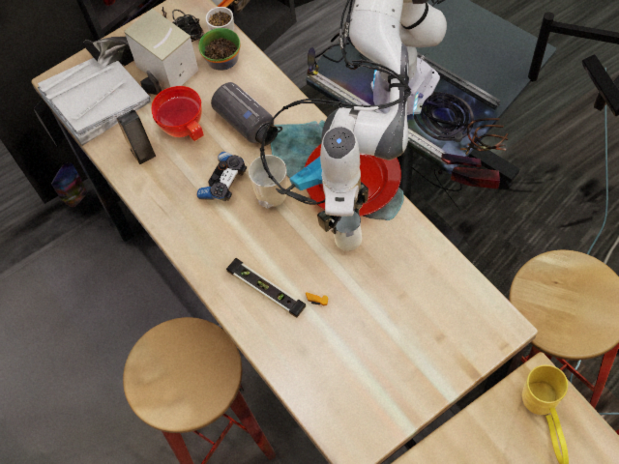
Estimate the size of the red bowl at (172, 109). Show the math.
Physical span ≈ 14.6 cm
Edge pixels: (175, 86), (178, 137)
Span in pixels = √((178 - 175)² + (137 - 86)²) = 51 px
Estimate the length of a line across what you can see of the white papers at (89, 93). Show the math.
Physical span ≈ 23.6 cm
Edge pixels: (57, 110), (129, 74)
Span in pixels = √((129 - 57)² + (110 - 74)²) = 80 px
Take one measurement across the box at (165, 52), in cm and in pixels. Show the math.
Physical span ≈ 22.4 cm
Edge pixels: (130, 26), (194, 74)
Span in pixels = √((194 - 130)² + (74 - 26)²) = 80 px
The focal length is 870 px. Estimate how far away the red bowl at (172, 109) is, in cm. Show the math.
Depth = focal length × physical span / span in pixels = 870 × 14.6 / 51 = 249.1 cm
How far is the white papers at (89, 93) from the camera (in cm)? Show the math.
Depth = focal length × physical span / span in pixels = 870 × 23.6 / 80 = 256.6 cm
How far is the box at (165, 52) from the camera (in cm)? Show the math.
Depth = focal length × physical span / span in pixels = 870 × 22.4 / 80 = 243.6 cm
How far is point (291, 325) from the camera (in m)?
2.152
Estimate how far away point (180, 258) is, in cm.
226.0
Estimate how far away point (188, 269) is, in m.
2.244
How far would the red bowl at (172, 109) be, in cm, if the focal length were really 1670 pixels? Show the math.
Depth = focal length × physical span / span in pixels = 1670 × 14.6 / 51 = 478.1 cm
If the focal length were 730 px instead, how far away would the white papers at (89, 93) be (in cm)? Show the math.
Depth = focal length × physical span / span in pixels = 730 × 23.6 / 80 = 215.3 cm
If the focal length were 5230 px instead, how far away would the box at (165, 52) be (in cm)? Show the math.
Depth = focal length × physical span / span in pixels = 5230 × 22.4 / 80 = 1464.4 cm
